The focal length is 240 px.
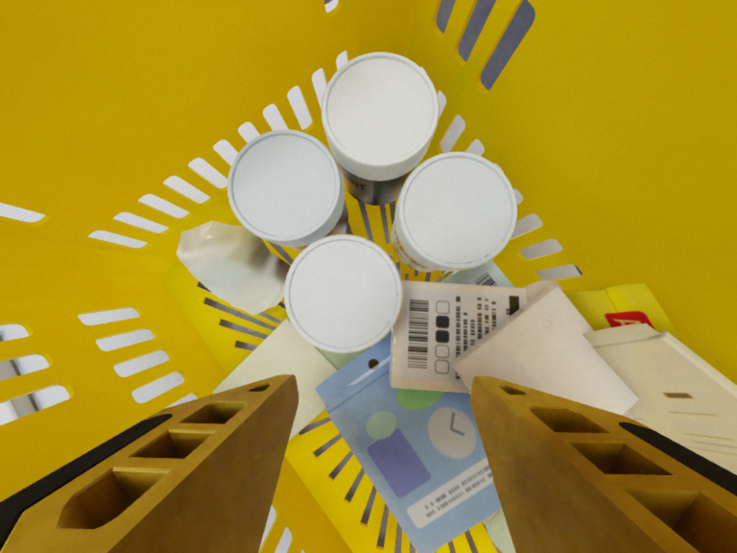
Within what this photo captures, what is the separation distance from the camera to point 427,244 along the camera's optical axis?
0.350 feet

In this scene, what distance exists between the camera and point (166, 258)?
0.16m

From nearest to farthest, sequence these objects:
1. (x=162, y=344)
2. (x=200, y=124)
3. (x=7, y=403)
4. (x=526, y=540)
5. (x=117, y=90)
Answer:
1. (x=526, y=540)
2. (x=117, y=90)
3. (x=200, y=124)
4. (x=162, y=344)
5. (x=7, y=403)

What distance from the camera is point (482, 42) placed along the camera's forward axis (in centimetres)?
9.3

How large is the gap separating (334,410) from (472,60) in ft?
0.60

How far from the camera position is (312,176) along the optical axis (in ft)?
0.36

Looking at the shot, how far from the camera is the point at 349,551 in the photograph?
15.7 cm

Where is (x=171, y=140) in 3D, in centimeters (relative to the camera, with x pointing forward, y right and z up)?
(10.7, -9.0, 6.2)

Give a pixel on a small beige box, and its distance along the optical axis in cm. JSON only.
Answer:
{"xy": [469, 317], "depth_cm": 12.5}

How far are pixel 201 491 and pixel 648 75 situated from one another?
0.15 metres

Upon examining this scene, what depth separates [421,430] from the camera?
0.13 m

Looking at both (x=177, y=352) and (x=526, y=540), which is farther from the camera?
(x=177, y=352)

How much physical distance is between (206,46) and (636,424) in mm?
175

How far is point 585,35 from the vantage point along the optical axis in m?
0.07

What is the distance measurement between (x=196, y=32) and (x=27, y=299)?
136 millimetres

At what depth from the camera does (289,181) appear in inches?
4.38

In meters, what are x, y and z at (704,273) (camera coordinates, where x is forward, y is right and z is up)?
(0.080, 0.114, 0.001)

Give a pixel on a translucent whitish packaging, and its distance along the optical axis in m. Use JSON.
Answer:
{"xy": [228, 267], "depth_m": 0.127}

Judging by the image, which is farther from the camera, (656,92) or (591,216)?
(591,216)
